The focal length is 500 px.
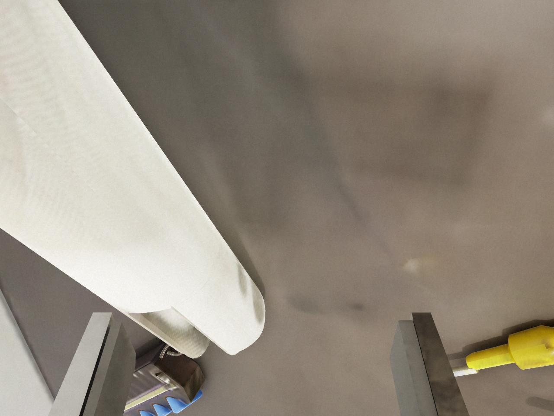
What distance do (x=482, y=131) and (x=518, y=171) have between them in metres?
0.020

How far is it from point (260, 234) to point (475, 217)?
9.0 cm

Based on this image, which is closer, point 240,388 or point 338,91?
point 338,91

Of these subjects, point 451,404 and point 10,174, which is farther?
point 10,174

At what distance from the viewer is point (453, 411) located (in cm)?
9.0

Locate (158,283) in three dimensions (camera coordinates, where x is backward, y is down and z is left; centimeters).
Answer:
(-17.8, 2.7, 4.2)

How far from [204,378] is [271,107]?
7.60 inches

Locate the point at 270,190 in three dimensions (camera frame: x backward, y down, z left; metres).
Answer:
(-0.210, -0.007, 0.003)

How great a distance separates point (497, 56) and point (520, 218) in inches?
2.52

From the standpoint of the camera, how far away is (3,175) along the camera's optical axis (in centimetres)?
13.3

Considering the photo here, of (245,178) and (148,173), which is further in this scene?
(245,178)

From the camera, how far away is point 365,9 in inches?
6.19

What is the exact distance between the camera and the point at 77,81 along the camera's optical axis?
0.135m

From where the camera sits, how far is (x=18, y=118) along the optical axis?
12.3cm

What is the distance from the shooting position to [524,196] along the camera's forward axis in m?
0.182

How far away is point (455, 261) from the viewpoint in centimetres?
20.7

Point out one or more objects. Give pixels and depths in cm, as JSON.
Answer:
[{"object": "yellow screwdriver", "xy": [533, 350], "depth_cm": 20.9}]

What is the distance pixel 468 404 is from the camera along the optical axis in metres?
0.262
